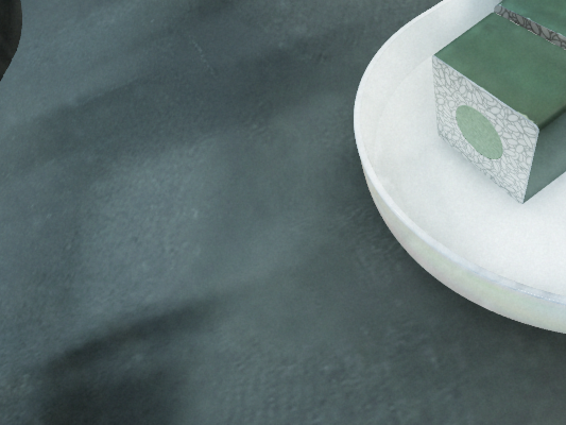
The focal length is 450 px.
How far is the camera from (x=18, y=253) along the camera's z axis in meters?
0.190

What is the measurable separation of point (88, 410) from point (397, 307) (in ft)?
0.322

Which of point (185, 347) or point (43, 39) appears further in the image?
point (43, 39)

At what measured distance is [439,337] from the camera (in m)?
0.120

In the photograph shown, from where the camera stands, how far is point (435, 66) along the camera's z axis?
0.404 ft

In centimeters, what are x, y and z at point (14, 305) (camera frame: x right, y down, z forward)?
(-10.0, 3.5, 17.5)

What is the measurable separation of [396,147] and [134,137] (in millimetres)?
124

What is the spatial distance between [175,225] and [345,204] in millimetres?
65

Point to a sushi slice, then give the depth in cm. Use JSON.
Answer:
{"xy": [550, 111], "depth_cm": 10.1}

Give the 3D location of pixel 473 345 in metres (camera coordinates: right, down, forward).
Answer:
(0.050, 0.035, 0.116)

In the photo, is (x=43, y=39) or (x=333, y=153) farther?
(x=43, y=39)

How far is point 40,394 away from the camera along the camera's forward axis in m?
0.149

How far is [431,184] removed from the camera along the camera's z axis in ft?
0.467

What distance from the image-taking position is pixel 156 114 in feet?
0.708

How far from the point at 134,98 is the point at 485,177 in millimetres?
170

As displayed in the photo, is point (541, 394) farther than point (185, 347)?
No

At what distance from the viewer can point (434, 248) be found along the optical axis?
96 millimetres

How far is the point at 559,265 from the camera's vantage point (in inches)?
4.62
